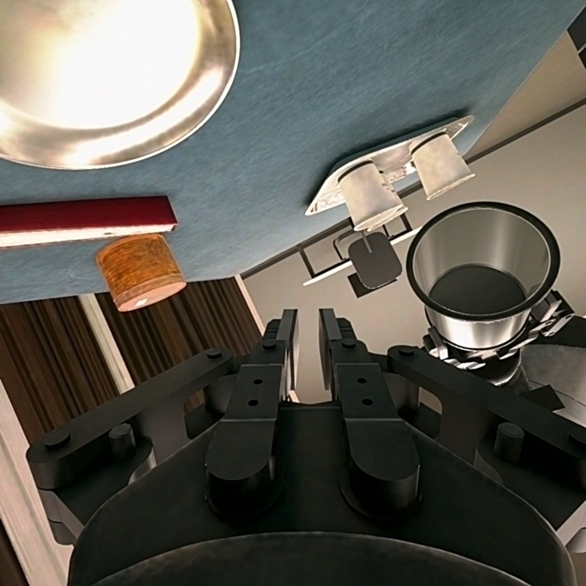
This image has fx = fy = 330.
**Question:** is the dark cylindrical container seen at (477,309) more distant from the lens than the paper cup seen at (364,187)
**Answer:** No

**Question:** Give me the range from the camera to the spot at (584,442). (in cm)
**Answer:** 6.8

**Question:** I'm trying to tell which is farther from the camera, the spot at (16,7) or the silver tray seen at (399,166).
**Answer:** silver tray seen at (399,166)

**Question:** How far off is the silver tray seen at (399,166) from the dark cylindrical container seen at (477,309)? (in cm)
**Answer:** 41.6

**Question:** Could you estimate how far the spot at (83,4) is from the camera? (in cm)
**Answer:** 13.4

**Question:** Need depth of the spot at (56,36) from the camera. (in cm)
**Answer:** 14.0

